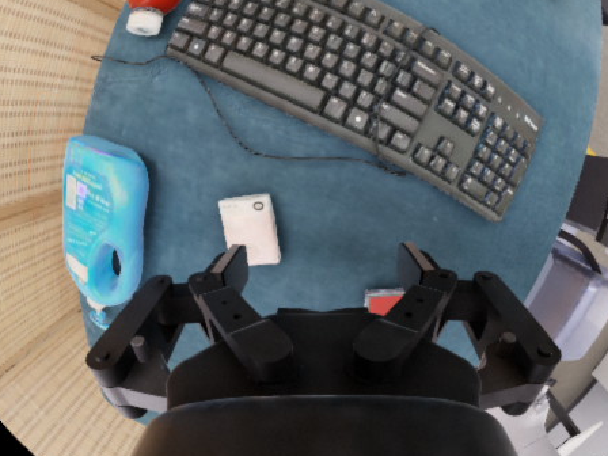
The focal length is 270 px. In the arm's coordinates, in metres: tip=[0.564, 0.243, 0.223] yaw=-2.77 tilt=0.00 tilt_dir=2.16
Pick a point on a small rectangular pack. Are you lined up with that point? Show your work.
Small rectangular pack: at (257, 213)
Where the gripper would land: (321, 201)
Gap right in the picture ≈ -0.065 m
Gap up in the picture ≈ -0.007 m
Picture right, in the arm's axes = (cos(yaw), sin(yaw)) = (cos(-2.77), sin(-2.77)) = (-0.932, -0.363)
Picture up, in the arm's axes = (-sin(yaw), cos(yaw)) = (0.363, -0.932)
Move = gap right × picture right + gap up × picture up = -0.065 × (-0.932, -0.363) + (-0.007) × (0.363, -0.932) = (0.058, 0.030) m
Goal = tip + move = (0.564, 0.243) + (0.058, 0.030) = (0.622, 0.273) m
Distance to move = √(0.058² + 0.030²) = 0.065 m
Lined up (within 0.02 m)? 0.065 ≥ 0.02, so no
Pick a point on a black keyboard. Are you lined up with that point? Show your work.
Black keyboard: at (297, 67)
Where the gripper would land: (321, 201)
Gap right in the picture ≈ -0.021 m
Gap up in the picture ≈ 0.136 m
Picture right, in the arm's axes = (cos(yaw), sin(yaw)) = (cos(-2.77), sin(-2.77)) = (-0.932, -0.363)
Picture up, in the arm's axes = (-sin(yaw), cos(yaw)) = (0.363, -0.932)
Move = gap right × picture right + gap up × picture up = -0.021 × (-0.932, -0.363) + 0.136 × (0.363, -0.932) = (0.069, -0.119) m
Goal = tip + move = (0.564, 0.243) + (0.069, -0.119) = (0.633, 0.124) m
Distance to move = √(0.069² + (-0.119)²) = 0.138 m
Lined up (within 0.02 m)? 0.138 ≥ 0.02, so no
